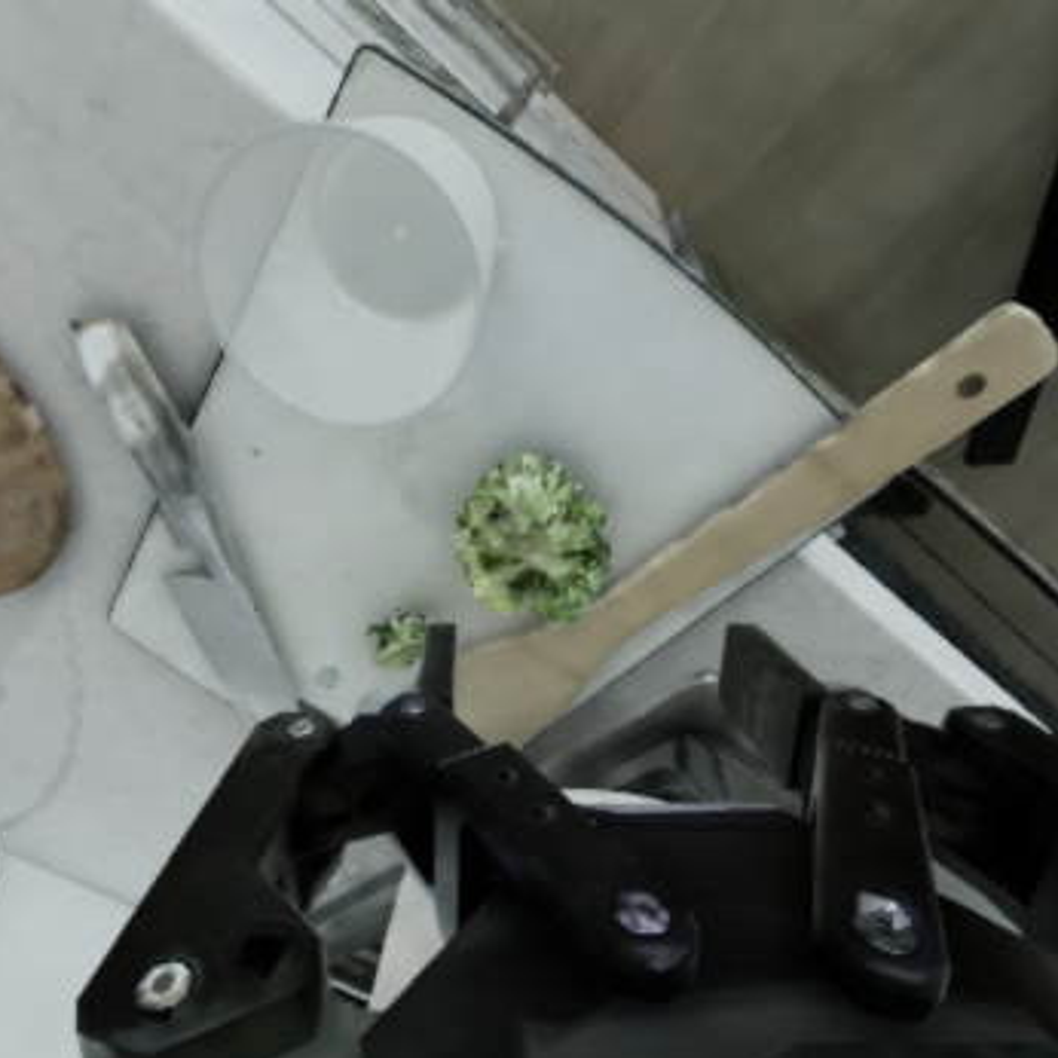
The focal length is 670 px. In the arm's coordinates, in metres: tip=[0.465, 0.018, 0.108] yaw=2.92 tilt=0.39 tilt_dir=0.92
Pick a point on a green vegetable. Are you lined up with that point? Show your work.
Green vegetable: at (521, 499)
Spot straight below the gripper: (590, 464)
Error right in the picture: about -0.023 m
Error up in the picture: about -0.001 m
Picture right, in the arm's axes = (cos(yaw), sin(yaw)) = (cos(2.92), sin(2.92)) = (-0.976, 0.220)
Picture up, in the arm's axes = (-sin(yaw), cos(yaw)) = (-0.220, -0.976)
Move = error right * picture right + error up * picture up = -0.023 * (-0.976, 0.220) + (-0.001) * (-0.220, -0.976) = (0.023, -0.004) m
Goal = tip + move = (0.465, 0.018) + (0.023, -0.004) = (0.488, 0.014) m
Length of the move = sqrt(0.023^2 + (-0.004)^2) = 0.023 m
Lined up (within 0.02 m)? 0.023 >= 0.02, so no
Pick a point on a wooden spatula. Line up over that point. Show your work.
Wooden spatula: at (931, 411)
Spot straight below the gripper: (590, 464)
Error right in the picture: about 0.100 m
Error up in the picture: about 0.035 m
Picture right, in the arm's axes = (cos(yaw), sin(yaw)) = (cos(2.92), sin(2.92)) = (-0.976, 0.220)
Picture up, in the arm's axes = (-sin(yaw), cos(yaw)) = (-0.220, -0.976)
Move = error right * picture right + error up * picture up = 0.100 * (-0.976, 0.220) + 0.035 * (-0.220, -0.976) = (-0.105, -0.012) m
Goal = tip + move = (0.465, 0.018) + (-0.105, -0.012) = (0.360, 0.006) m
Length of the move = sqrt((-0.105)^2 + (-0.012)^2) = 0.106 m
Already lined up (within 0.02 m)? 0.106 >= 0.02, so no
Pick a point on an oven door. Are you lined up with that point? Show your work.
Oven door: at (934, 481)
Spot straight below the gripper: (590, 464)
Error right in the picture: about 0.258 m
Error up in the picture: about -0.127 m
Picture right, in the arm's axes = (cos(yaw), sin(yaw)) = (cos(2.92), sin(2.92)) = (-0.976, 0.220)
Picture up, in the arm's axes = (-sin(yaw), cos(yaw)) = (-0.220, -0.976)
Move = error right * picture right + error up * picture up = 0.258 * (-0.976, 0.220) + (-0.127) * (-0.220, -0.976) = (-0.224, 0.181) m
Goal = tip + move = (0.465, 0.018) + (-0.224, 0.181) = (0.241, 0.199) m
Length of the move = sqrt((-0.224)^2 + 0.181^2) = 0.288 m
Lined up (within 0.02 m)? 0.288 >= 0.02, so no
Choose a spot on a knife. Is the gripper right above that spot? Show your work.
Knife: at (133, 395)
Spot straight below the gripper: (590, 464)
Error right in the picture: about -0.166 m
Error up in the picture: about 0.019 m
Picture right, in the arm's axes = (cos(yaw), sin(yaw)) = (cos(2.92), sin(2.92)) = (-0.976, 0.220)
Picture up, in the arm's axes = (-sin(yaw), cos(yaw)) = (-0.220, -0.976)
Move = error right * picture right + error up * picture up = -0.166 * (-0.976, 0.220) + 0.019 * (-0.220, -0.976) = (0.158, -0.055) m
Goal = tip + move = (0.465, 0.018) + (0.158, -0.055) = (0.623, -0.037) m
Length of the move = sqrt(0.158^2 + (-0.055)^2) = 0.167 m
Lined up (within 0.02 m)? 0.167 >= 0.02, so no
